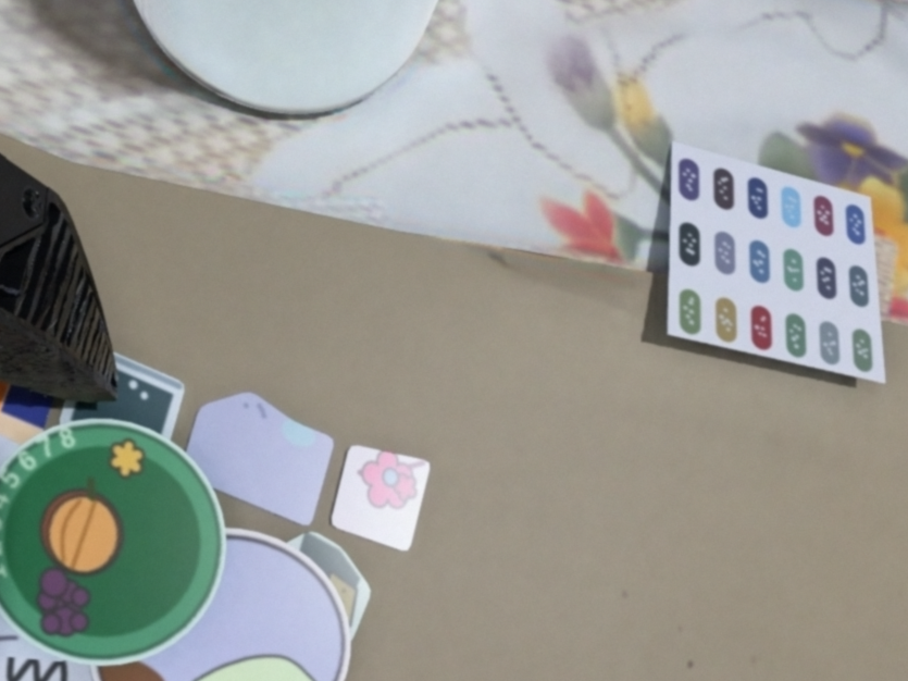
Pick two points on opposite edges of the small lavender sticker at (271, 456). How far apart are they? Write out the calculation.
Physical size ~ 3.3 cm
Edges: (193, 424), (324, 478)
Size in pixels = sqrt((324 - 193)**2 + (478 - 424)**2) = 142 px
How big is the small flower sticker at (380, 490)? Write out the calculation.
Physical size ~ 2.2 cm
Edges: (369, 539), (390, 452)
Size in pixels = sqrt((390 - 369)**2 + (539 - 452)**2) = 89 px
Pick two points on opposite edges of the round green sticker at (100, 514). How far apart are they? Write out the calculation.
Physical size ~ 5.4 cm
Edges: (100, 419), (100, 665)
Size in pixels = 665 - 419 = 246 px
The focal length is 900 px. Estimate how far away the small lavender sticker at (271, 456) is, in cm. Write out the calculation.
Distance from the camera = focal length * physical size / size in pixels = 900 * 3.3 / 142 = 20.9 cm
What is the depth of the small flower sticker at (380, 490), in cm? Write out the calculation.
Distance from the camera = focal length * physical size / size in pixels = 900 * 2.2 / 89 = 22.2 cm
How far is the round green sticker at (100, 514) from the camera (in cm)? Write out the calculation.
Distance from the camera = focal length * physical size / size in pixels = 900 * 5.4 / 246 = 19.8 cm
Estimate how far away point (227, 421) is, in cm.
21.4
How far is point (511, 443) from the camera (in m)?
0.231
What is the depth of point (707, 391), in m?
0.244
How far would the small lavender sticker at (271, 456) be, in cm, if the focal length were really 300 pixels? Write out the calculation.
Distance from the camera = focal length * physical size / size in pixels = 300 * 3.3 / 142 = 7.0 cm
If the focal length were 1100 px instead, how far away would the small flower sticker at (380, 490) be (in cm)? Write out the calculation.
Distance from the camera = focal length * physical size / size in pixels = 1100 * 2.2 / 89 = 27.2 cm
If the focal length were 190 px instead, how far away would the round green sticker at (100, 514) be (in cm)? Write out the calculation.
Distance from the camera = focal length * physical size / size in pixels = 190 * 5.4 / 246 = 4.2 cm
